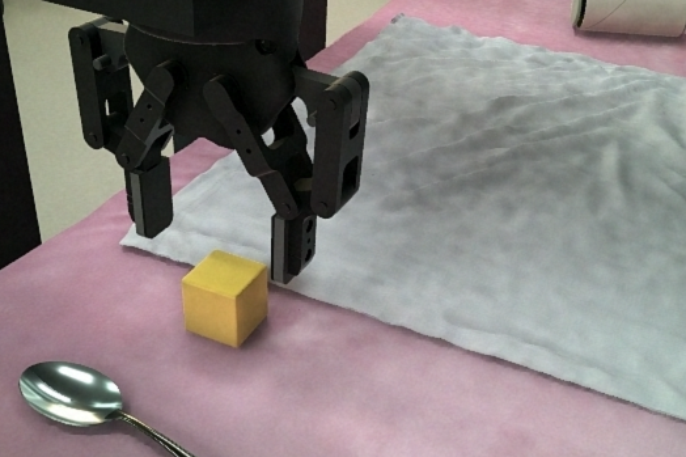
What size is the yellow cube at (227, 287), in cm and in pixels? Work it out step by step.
True size ≈ 4.3 cm
Opposite edges: (211, 338), (238, 256)
Apparent size = √((238 − 211)² + (338 − 256)²) = 86 px
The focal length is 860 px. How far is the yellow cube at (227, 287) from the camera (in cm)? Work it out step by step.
Distance = focal length × true size ÷ apparent size = 860 × 4.3 ÷ 86 = 43.0 cm
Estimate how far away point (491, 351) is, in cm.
42.9
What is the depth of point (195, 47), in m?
0.356
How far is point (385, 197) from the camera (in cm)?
54.7
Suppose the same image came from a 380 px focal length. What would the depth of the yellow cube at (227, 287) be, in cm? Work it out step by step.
Distance = focal length × true size ÷ apparent size = 380 × 4.3 ÷ 86 = 19.0 cm
